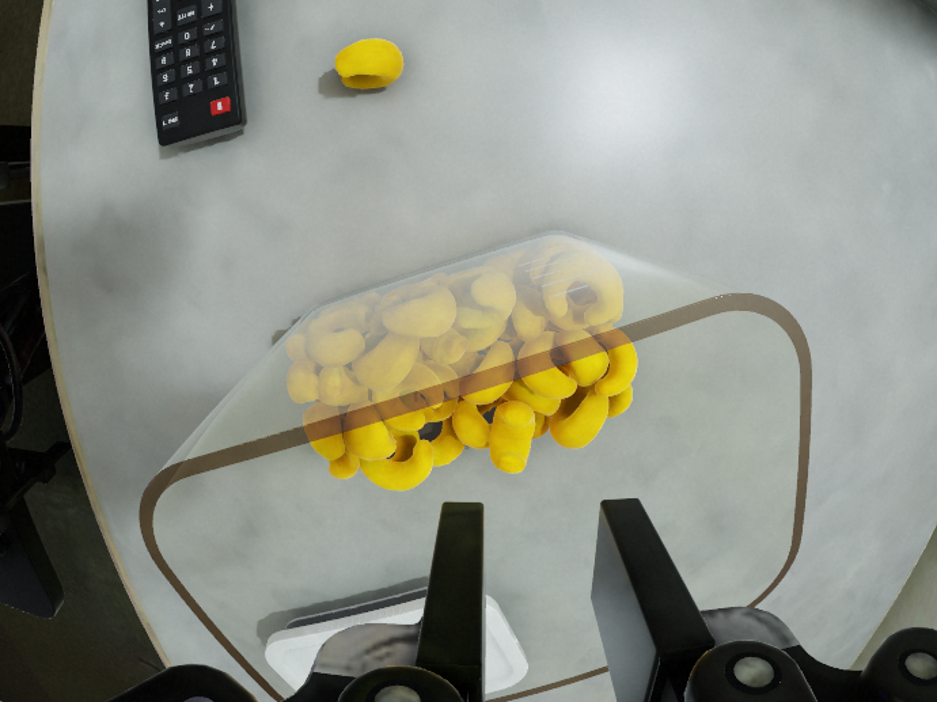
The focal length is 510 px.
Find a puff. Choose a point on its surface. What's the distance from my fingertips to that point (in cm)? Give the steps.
Where the fingertips would meet: at (545, 550), depth ≈ 8.3 cm
Puff: at (503, 435), depth ≈ 22.6 cm
Ahead = object depth - fingertip depth = 22.6 - 8.3 = 14.3 cm
Right of the fingertips ≈ -0.6 cm
Down from the fingertips ≈ 0.6 cm
Distance = sqrt(ahead^2 + right^2 + down^2) = sqrt(14.3^2 + (-0.6)^2 + 0.6^2) = 14.3 cm
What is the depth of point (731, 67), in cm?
21.9
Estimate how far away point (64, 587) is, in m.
1.12
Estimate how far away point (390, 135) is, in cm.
21.2
